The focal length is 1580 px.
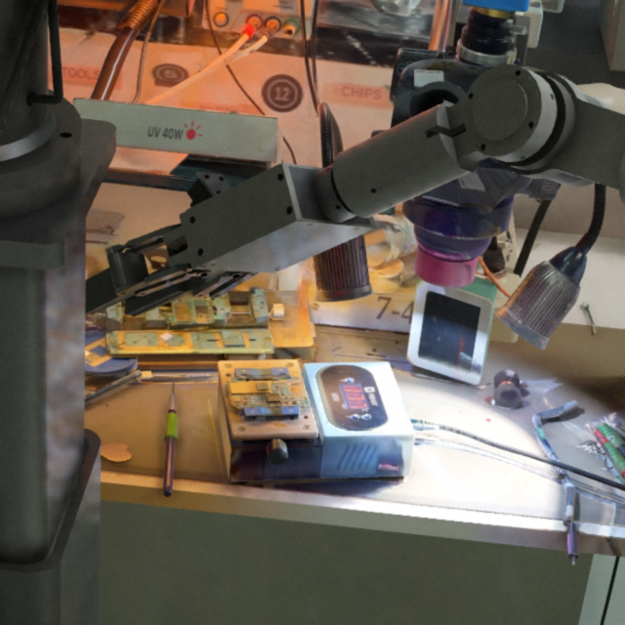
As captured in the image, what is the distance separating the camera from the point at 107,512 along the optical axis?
2.02 m

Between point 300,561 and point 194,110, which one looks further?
point 300,561

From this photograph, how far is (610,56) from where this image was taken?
1.62 m

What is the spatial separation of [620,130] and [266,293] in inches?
25.92

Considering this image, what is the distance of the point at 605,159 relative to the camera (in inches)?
37.59

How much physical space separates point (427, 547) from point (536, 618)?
7.15 inches

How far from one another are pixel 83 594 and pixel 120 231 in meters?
0.69

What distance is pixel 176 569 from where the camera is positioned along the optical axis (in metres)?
2.06

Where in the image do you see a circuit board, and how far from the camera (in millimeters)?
(236, 389), 1332 millimeters

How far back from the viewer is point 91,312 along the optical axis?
1.14 metres

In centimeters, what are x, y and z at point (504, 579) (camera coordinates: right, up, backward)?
(24.6, -34.2, -202.3)

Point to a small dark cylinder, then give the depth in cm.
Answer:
(511,382), 144.8 cm

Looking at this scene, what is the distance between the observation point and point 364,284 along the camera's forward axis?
4.296 feet

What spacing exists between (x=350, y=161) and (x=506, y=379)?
19.37 inches

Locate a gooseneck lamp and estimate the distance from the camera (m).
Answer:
[327,149], 1.306 m

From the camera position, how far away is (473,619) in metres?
2.06

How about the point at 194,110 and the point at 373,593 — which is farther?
the point at 373,593

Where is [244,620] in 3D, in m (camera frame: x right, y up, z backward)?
(-0.090, -0.407, -2.089)

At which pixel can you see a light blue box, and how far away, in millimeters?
(344,407), 1335 millimeters

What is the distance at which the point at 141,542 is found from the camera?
6.680 feet
